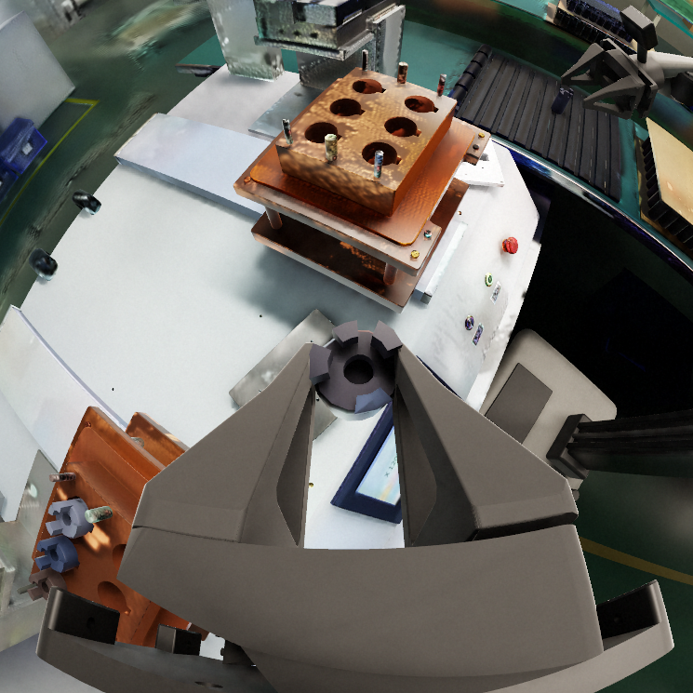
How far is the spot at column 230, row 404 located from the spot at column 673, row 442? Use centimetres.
about 75.7 centimetres

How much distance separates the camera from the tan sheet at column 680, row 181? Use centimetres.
about 41.9 centimetres

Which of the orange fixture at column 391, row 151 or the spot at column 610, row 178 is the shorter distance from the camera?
the orange fixture at column 391, row 151

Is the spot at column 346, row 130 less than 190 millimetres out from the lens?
no

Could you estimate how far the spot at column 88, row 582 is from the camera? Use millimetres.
about 179 millimetres

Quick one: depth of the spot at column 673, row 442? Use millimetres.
about 440 millimetres

